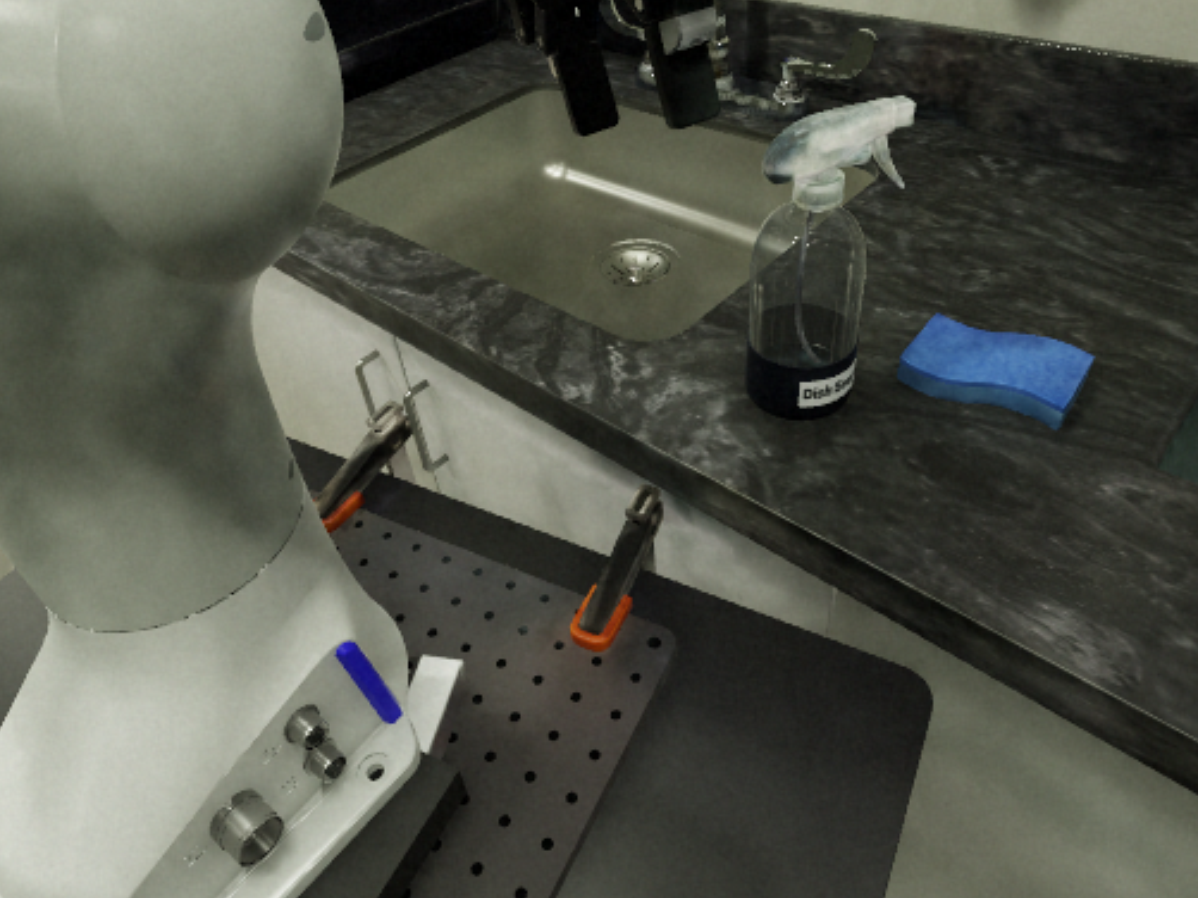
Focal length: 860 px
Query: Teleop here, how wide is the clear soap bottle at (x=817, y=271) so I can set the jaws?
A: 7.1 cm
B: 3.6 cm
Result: A
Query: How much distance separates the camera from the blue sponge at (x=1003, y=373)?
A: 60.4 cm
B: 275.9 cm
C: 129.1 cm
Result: A
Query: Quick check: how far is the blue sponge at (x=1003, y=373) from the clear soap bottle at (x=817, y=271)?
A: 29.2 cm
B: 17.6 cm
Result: B
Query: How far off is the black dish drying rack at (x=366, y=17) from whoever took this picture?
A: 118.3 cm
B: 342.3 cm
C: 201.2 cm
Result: A
